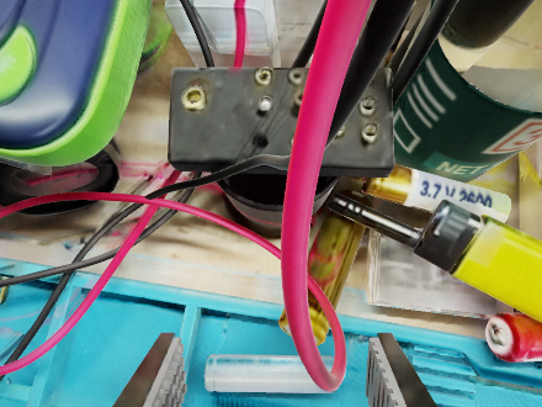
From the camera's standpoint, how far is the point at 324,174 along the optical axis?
0.134 metres

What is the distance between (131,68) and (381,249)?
0.388 ft

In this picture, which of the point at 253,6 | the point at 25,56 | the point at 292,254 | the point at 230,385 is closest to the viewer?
the point at 292,254

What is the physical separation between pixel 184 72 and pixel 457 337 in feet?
0.468

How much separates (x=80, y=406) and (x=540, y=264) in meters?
0.177

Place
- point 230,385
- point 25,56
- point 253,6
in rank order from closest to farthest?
point 25,56 → point 253,6 → point 230,385

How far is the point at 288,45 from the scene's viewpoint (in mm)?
188

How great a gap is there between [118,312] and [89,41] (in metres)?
0.106

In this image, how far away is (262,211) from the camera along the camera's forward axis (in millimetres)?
136

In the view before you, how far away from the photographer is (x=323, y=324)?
0.133m

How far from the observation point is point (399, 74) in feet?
0.422

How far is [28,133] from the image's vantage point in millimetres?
105

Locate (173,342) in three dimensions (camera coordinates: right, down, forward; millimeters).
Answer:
(-31, 44, 123)

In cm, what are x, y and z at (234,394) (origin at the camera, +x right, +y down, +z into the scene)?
(-1.4, 7.6, 15.3)

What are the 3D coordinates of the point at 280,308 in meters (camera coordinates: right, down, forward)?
(0.004, 0.042, 0.152)

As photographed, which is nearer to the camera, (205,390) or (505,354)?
(505,354)

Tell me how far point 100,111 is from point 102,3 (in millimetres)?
29

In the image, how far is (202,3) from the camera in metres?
0.125

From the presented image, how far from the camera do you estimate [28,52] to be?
0.102 meters

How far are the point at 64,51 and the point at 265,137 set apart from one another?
62mm

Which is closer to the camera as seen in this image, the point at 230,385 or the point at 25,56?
the point at 25,56

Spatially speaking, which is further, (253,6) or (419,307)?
(419,307)

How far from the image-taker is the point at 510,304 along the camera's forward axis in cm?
13.1
